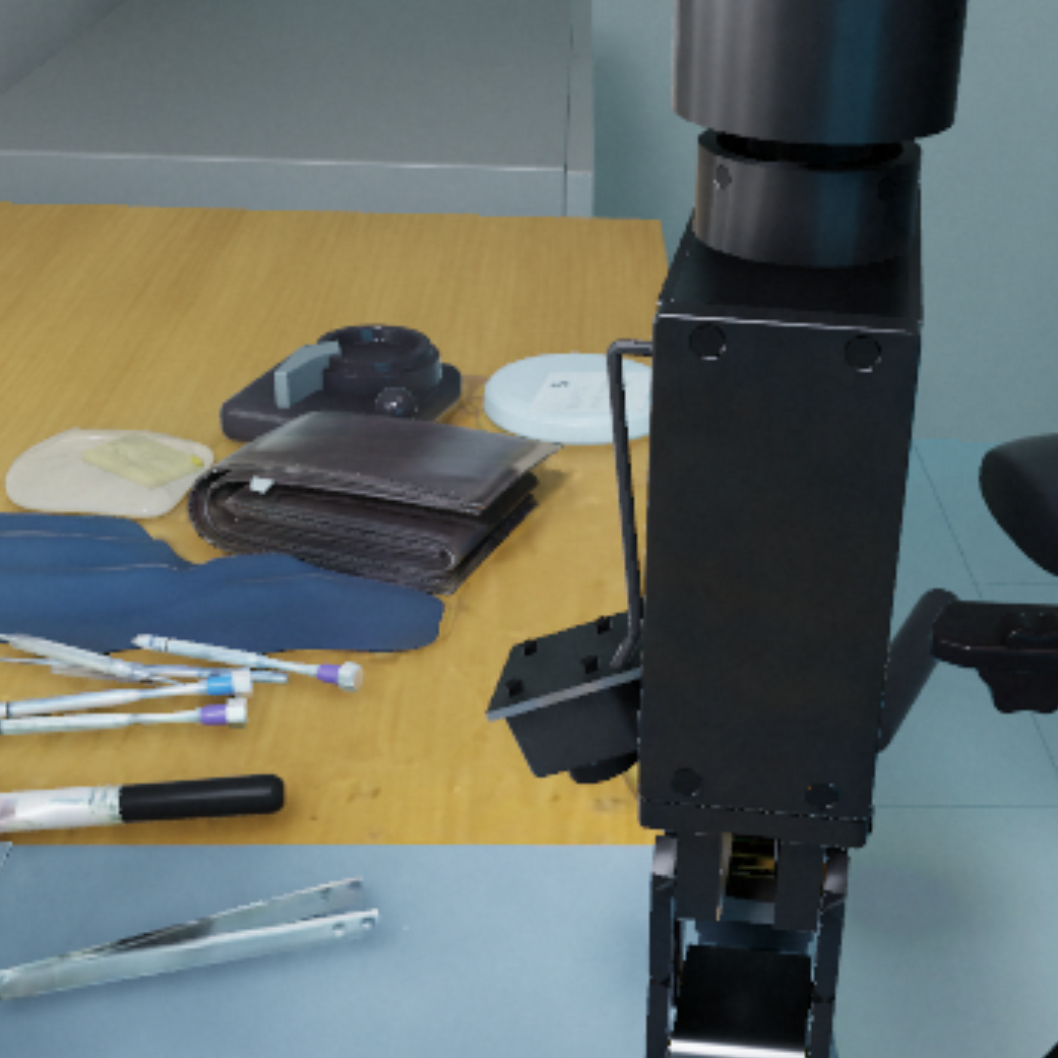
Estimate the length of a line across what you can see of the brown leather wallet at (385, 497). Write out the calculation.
Physical size ≈ 12.2 cm
Opposite edges: (217, 464), (520, 524)
Apparent size = sqrt((520 - 217)^2 + (524 - 464)^2) = 309 px
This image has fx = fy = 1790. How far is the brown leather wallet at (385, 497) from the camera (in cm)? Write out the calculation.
Distance from the camera = focal length * physical size / apparent size = 1790 * 12.2 / 309 = 70.7 cm
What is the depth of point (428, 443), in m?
0.725
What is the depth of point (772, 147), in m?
0.289
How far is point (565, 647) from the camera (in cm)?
35.4
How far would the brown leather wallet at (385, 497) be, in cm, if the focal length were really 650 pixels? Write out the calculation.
Distance from the camera = focal length * physical size / apparent size = 650 * 12.2 / 309 = 25.7 cm
